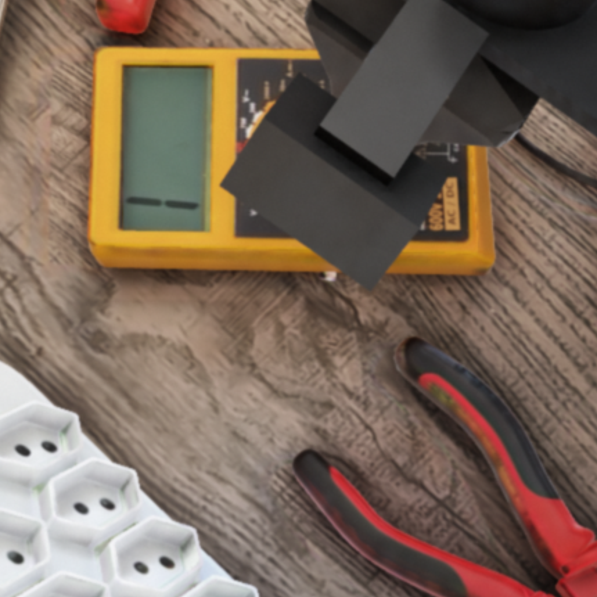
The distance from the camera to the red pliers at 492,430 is 19.5 inches.
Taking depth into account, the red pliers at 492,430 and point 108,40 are 7.5 inches apart.
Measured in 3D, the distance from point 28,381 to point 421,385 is 4.8 inches.
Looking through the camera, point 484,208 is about 20.5 inches away.
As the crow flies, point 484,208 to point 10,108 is 6.5 inches.
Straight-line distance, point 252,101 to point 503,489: 5.8 inches.
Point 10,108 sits 22.1 inches from the camera.
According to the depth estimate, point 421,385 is 20.0 inches from the camera.
